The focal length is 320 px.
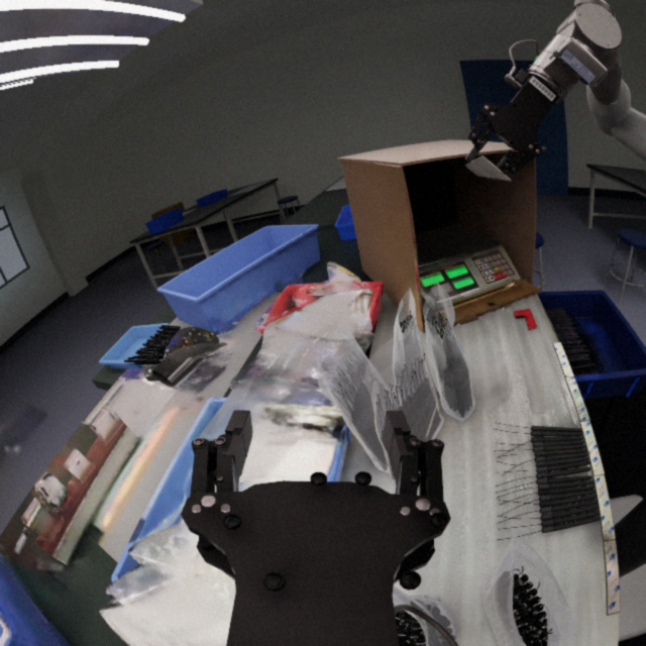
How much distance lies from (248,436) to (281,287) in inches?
40.92

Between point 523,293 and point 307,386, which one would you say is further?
point 523,293

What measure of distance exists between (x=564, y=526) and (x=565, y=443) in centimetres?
15.3

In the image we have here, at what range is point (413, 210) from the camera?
1.06 meters

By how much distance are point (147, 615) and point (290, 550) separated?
0.38 metres

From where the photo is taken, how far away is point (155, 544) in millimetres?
315

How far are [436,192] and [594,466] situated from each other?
984 millimetres

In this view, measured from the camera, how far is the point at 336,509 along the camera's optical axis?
0.312ft

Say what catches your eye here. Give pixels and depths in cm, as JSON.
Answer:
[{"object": "filled bag", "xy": [511, 586], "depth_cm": 15.5}, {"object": "blue crate", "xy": [253, 280], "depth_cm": 105.5}]

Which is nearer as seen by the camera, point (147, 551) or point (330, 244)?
point (147, 551)

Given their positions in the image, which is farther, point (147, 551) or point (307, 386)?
point (307, 386)

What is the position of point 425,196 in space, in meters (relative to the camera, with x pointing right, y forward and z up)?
(0.362, 1.045, 0.448)

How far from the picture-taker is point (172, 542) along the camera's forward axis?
0.32 m

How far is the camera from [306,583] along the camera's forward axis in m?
0.07

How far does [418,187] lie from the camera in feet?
3.36

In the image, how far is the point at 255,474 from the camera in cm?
45.1

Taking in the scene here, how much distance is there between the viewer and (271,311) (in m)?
0.88

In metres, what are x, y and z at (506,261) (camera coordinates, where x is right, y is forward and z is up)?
(0.540, 0.838, 0.180)
